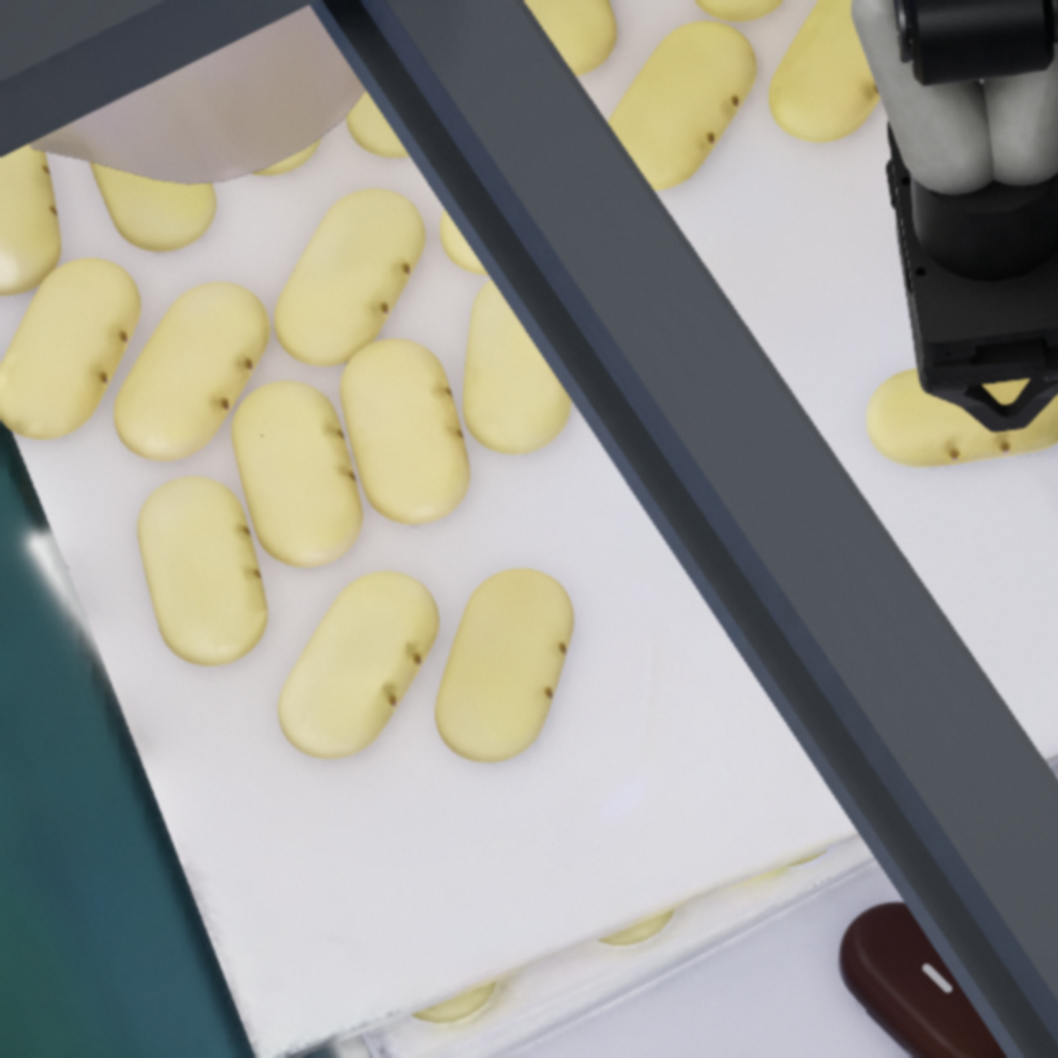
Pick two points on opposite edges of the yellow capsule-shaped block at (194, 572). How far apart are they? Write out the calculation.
Physical size ~ 4.2 cm
Edge pixels: (147, 584), (255, 557)
Size in pixels = sqrt((255 - 147)**2 + (584 - 557)**2) = 111 px
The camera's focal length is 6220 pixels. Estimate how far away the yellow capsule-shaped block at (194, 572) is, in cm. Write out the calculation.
Depth = focal length * physical size / size in pixels = 6220 * 4.2 / 111 = 235.4 cm
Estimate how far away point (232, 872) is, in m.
2.30
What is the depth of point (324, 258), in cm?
242.4
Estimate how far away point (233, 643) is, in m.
2.34
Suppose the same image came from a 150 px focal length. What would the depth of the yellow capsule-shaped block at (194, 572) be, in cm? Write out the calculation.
Depth = focal length * physical size / size in pixels = 150 * 4.2 / 111 = 5.7 cm
